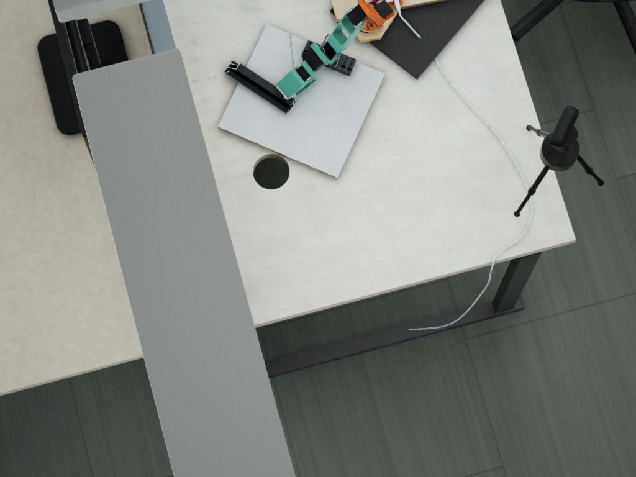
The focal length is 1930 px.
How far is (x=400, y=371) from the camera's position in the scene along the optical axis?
490.1 cm

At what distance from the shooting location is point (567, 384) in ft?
16.06

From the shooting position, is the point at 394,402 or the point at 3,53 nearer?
the point at 3,53

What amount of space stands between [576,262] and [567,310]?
130mm

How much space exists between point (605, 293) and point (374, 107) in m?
1.01

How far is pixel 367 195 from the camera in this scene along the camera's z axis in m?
4.24

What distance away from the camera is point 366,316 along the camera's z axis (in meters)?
4.93

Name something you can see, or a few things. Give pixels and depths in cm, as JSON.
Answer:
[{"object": "grey board", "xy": [348, 100], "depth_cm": 427.2}, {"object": "black profile", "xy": [283, 104], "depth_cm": 426.6}]

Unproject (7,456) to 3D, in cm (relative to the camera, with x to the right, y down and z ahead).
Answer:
(-78.1, 54.9, 484.2)

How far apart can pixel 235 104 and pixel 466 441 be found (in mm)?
1146

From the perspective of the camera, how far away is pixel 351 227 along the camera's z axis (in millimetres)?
4217

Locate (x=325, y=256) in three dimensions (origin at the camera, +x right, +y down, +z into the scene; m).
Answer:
(0.017, 0.040, 4.201)

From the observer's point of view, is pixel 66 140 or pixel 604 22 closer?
pixel 66 140

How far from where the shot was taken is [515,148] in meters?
4.26

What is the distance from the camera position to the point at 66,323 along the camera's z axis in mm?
4162

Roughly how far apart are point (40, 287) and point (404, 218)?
80.5 centimetres

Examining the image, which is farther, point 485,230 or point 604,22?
point 604,22

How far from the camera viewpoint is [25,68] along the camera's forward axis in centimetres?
430.2
